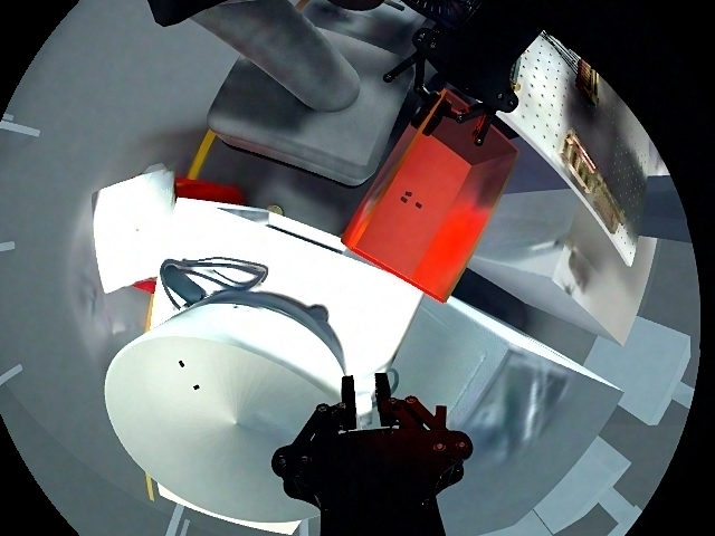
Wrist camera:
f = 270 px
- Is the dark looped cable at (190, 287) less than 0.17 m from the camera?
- no
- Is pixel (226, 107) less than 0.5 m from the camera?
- no
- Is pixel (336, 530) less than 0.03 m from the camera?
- no
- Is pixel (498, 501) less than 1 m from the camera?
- yes
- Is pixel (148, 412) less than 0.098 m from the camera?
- no
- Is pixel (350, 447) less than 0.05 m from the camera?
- no
